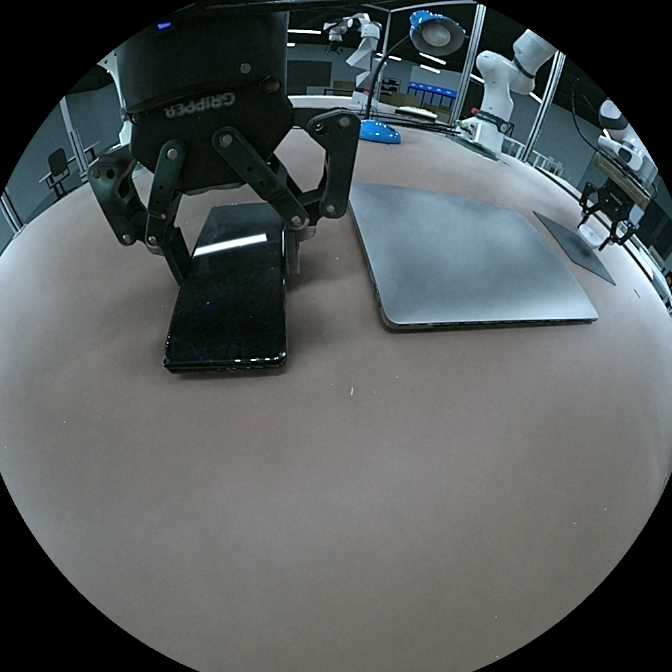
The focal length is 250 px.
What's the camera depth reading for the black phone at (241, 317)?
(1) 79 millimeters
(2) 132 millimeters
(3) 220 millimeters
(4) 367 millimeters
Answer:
2
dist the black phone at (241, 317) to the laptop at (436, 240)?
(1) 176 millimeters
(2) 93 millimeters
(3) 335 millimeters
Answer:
1
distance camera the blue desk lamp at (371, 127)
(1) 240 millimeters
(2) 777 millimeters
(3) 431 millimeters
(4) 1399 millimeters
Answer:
3
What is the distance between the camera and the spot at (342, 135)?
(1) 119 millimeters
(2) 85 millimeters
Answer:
2
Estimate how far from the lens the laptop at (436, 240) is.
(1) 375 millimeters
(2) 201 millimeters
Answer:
2
